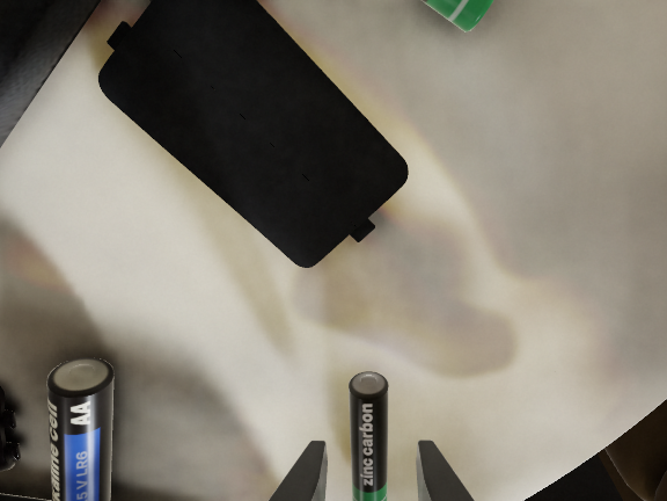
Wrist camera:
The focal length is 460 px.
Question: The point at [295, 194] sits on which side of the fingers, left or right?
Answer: Left.

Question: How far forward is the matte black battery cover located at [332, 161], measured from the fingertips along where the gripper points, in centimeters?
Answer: Approx. 1.3 cm.

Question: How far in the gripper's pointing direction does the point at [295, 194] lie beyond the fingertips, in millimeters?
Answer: Approx. 13 mm.

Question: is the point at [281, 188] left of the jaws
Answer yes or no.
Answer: Yes.

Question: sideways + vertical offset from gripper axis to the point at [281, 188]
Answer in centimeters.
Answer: Left: 1.9 cm, up: 6.8 cm.

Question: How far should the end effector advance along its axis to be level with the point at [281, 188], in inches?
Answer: Approx. 0.5 in.

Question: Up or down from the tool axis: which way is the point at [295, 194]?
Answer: Up.

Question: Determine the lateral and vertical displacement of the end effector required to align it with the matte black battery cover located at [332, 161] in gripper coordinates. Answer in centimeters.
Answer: Left: 0.8 cm, up: 7.4 cm.

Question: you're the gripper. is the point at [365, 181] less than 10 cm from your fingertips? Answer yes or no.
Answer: Yes.

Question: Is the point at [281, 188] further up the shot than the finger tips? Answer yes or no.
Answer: Yes.

